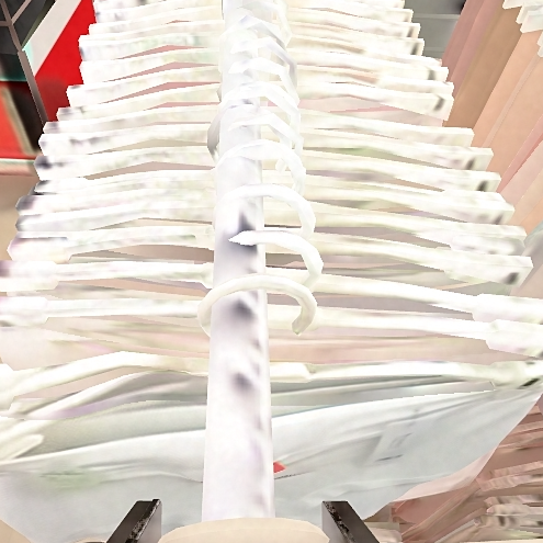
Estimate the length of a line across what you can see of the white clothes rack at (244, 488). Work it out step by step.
Physical size ≈ 1.9 cm
Opposite edges: (207, 406), (270, 404)
Apparent size = sqrt((270 - 207)^2 + (406 - 404)^2) = 63 px
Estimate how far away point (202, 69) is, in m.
0.340
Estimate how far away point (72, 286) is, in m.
0.257
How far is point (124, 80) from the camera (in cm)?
35.0
